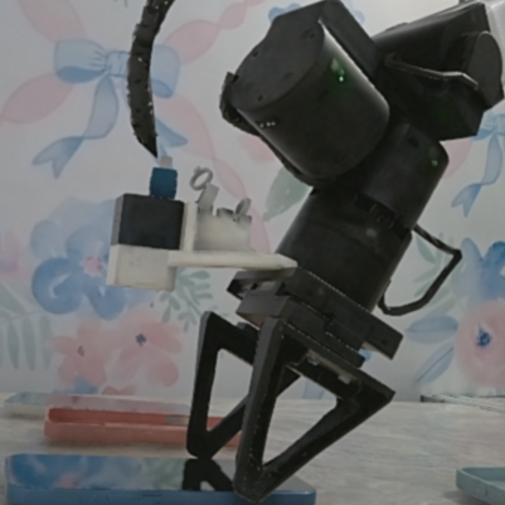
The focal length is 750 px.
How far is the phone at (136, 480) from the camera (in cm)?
36.3
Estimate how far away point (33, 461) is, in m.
0.371
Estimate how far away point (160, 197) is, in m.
0.375
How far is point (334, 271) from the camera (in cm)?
37.5
